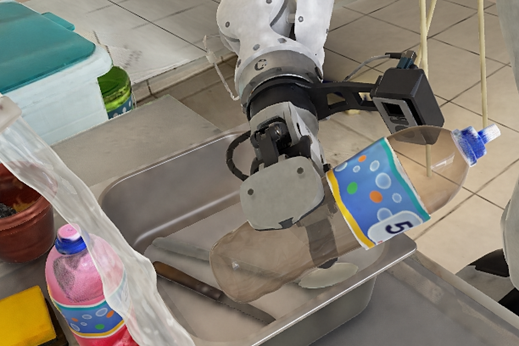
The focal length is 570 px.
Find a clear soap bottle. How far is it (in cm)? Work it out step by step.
Position in the image: (395, 188)
Edges: (217, 283), (497, 127)
Size in pixels = √((497 - 217)² + (283 - 127)²) = 321 px
True size ≈ 22.3 cm
Depth = focal length × true size / size in pixels = 570 × 22.3 / 321 = 39.6 cm
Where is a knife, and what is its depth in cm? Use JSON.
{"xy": [215, 294], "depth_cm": 68.2}
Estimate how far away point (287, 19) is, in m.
0.53
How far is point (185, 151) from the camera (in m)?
0.76
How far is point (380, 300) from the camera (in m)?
0.67
